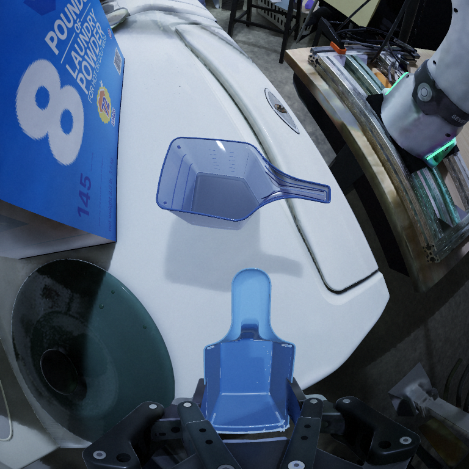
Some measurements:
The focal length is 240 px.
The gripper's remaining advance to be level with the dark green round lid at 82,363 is 45 mm.
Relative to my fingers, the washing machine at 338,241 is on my right.
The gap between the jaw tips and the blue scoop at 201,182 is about 191 mm.
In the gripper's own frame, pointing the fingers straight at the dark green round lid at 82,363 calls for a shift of 174 mm left and 20 mm down.
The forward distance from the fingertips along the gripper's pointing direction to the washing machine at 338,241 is 100 mm.
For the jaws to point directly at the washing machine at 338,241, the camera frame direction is up.
